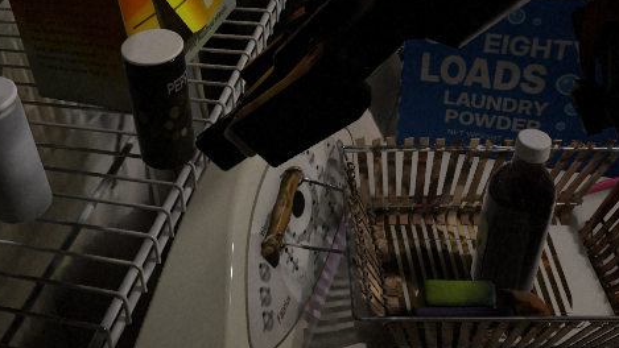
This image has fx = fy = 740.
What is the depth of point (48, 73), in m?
0.599
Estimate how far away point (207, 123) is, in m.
0.566
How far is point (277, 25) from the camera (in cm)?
133.3
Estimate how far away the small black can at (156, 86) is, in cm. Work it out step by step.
Physical size: about 9.7 cm
Endpoints: (149, 29), (167, 169)
Apparent size = sqrt((167 - 149)^2 + (169 - 29)^2) = 141 px
Distance = focal length * physical size / apparent size = 740 * 9.7 / 141 = 50.9 cm
